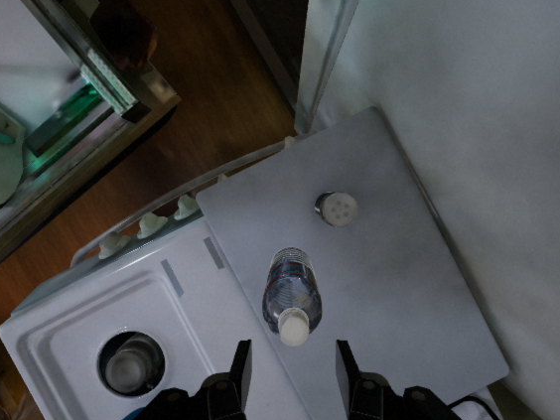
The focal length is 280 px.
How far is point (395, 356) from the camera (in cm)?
40.8
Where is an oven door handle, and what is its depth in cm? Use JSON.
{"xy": [222, 169], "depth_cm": 55.4}
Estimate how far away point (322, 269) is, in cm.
40.4
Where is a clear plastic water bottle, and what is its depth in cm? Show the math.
Position in the image: (284, 294)
Edge pixels: (264, 292), (317, 289)
Size in pixels = √((317 − 264)² + (292 − 289)²) = 53 px
Actual size ≈ 4.8 cm
Distance = focal length × actual size / size in pixels = 280 × 4.8 / 53 = 25.4 cm
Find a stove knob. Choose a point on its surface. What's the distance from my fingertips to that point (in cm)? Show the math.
Where the fingertips would meet: at (293, 352), depth ≈ 16.9 cm
Stove knob: at (152, 222), depth ≈ 46.1 cm
Ahead = object depth − fingertip depth = 46.1 − 16.9 = 29.2 cm
Right of the fingertips ≈ -22.6 cm
Down from the fingertips ≈ -5.4 cm
Total distance = √(ahead² + right² + down²) = √(29.2² + (-22.6)² + (-5.4)²) = 37.3 cm
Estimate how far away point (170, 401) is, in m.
0.112
